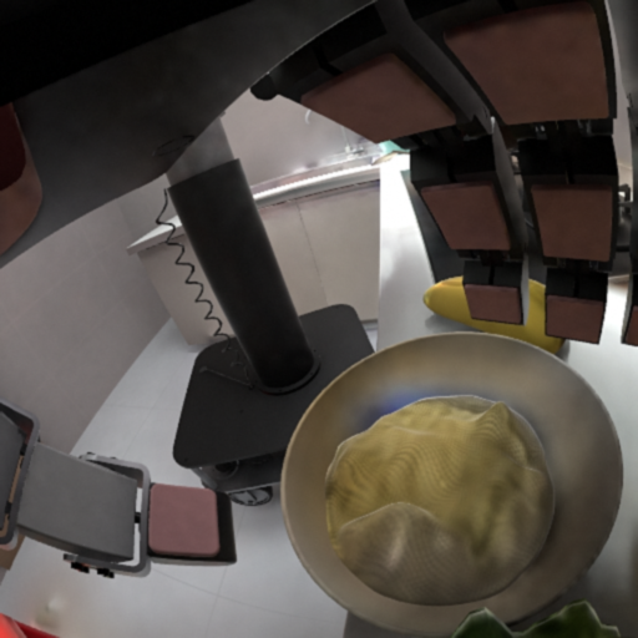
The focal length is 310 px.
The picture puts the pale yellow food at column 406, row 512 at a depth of 97 mm.
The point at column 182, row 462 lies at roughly 679 mm from the camera.
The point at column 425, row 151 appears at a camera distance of 83 mm.
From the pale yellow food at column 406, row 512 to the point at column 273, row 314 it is 622 mm.
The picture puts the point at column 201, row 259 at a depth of 623 mm.
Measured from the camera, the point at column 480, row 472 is 114 mm away.
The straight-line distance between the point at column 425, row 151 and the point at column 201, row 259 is 614 mm.
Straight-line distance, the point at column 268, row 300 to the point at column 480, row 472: 605 mm.
